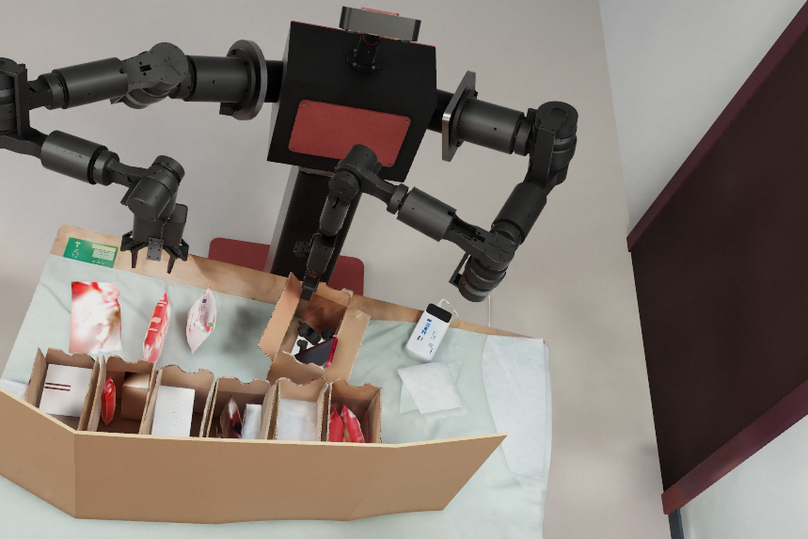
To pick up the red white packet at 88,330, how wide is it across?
Just about 11 centimetres.

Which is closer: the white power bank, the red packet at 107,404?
That would be the red packet.

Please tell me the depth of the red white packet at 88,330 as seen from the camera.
Looks like 228 centimetres.

